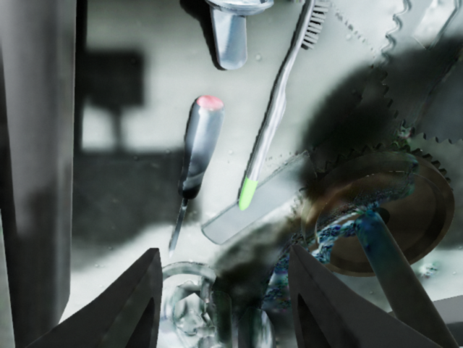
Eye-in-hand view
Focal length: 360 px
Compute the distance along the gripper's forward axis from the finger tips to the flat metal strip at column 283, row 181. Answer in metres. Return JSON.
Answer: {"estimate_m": 0.194}
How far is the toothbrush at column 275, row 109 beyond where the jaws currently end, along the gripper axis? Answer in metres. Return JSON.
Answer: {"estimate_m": 0.181}
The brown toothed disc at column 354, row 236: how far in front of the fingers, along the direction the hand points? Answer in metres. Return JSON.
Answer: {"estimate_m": 0.190}
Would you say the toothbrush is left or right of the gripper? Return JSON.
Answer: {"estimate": "right"}
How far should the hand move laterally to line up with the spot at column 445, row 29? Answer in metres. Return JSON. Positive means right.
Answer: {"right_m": 0.163}
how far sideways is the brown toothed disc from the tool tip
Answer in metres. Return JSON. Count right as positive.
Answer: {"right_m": 0.129}
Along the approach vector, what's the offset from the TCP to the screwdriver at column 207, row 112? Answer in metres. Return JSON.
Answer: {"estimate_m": 0.171}
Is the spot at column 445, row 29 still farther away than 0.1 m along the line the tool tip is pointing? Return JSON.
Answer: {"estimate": true}
